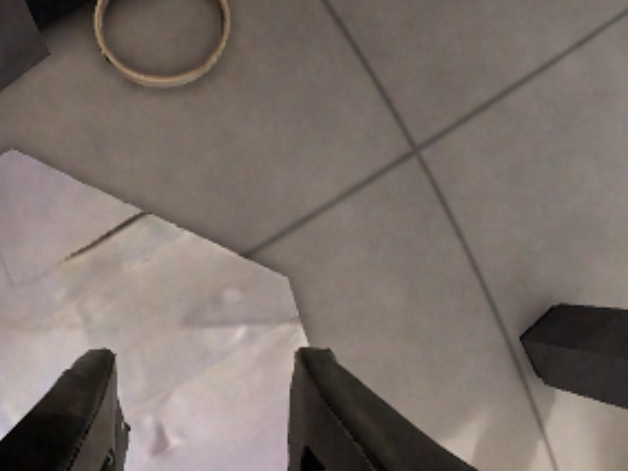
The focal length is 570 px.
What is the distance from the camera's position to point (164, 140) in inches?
13.56

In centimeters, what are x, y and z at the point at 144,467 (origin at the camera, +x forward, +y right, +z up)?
(33.6, -10.5, -15.2)

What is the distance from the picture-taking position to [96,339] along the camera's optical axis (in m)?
0.330

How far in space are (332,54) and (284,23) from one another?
0.039 meters

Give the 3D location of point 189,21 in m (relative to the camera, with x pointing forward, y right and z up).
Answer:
(0.348, -0.077, 0.142)

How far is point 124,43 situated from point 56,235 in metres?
0.132

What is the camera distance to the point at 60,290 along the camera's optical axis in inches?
12.73

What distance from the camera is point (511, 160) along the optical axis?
416mm

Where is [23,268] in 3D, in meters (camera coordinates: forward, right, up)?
(0.317, -0.178, -0.021)

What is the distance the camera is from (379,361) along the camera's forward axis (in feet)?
1.259

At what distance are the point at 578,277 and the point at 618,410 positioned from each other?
13.6cm

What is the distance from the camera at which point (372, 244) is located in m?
0.382

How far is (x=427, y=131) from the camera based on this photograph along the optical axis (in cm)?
39.5

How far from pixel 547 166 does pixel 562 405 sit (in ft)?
0.627

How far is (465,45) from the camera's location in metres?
0.406

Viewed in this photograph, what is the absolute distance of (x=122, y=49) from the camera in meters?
0.337

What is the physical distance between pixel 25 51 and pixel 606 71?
18.16 inches
